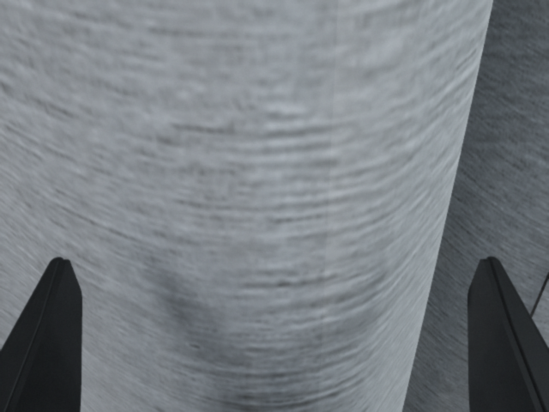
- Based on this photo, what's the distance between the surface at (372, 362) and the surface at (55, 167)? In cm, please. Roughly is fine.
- 9 centimetres
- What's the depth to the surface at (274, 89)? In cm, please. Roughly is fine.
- 10 centimetres
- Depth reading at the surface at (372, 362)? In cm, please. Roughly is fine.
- 16 centimetres
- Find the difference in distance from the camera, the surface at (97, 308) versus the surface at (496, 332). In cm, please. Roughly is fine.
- 5 centimetres
